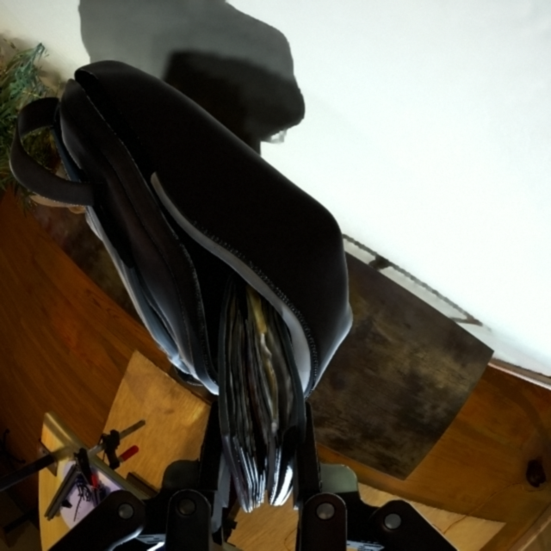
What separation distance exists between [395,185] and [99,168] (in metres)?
0.238

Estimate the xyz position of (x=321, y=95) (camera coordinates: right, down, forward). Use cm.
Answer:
(3.4, -13.2, 16.6)

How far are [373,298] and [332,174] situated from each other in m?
0.270

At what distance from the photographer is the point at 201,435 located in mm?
1256

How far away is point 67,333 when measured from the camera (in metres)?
1.431

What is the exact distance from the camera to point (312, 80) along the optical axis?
155 millimetres

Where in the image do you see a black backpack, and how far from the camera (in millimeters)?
[204,219], 110 millimeters

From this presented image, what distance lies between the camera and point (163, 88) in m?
0.113

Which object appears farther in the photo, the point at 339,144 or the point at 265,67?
the point at 339,144

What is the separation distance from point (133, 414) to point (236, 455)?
1.687 m

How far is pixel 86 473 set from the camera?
1.236 feet

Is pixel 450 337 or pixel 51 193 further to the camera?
pixel 450 337

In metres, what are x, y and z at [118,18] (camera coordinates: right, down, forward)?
(-0.145, -0.237, 0.137)

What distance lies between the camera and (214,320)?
0.505 meters

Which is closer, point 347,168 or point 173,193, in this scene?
point 173,193

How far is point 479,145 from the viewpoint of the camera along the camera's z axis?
118 millimetres

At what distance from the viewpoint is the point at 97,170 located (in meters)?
0.105

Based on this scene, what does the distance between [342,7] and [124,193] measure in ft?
0.457

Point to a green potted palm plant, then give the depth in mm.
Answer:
(4, 132), 268 mm
